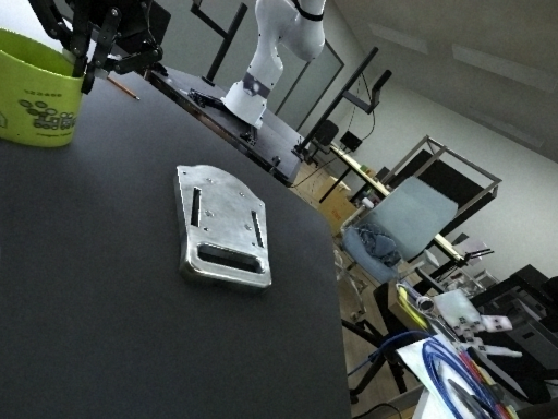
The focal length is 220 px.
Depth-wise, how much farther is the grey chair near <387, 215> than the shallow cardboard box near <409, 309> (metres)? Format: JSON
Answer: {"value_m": 0.718}
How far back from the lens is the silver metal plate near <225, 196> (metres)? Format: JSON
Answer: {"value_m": 0.412}
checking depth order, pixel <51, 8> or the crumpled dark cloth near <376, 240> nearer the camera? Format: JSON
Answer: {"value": "pixel <51, 8>"}
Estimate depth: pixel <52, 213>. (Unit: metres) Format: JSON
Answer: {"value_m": 0.226}
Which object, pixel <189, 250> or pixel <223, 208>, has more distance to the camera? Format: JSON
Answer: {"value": "pixel <223, 208>"}
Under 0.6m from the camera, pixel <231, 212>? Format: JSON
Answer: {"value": true}
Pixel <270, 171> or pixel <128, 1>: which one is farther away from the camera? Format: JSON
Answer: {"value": "pixel <270, 171>"}
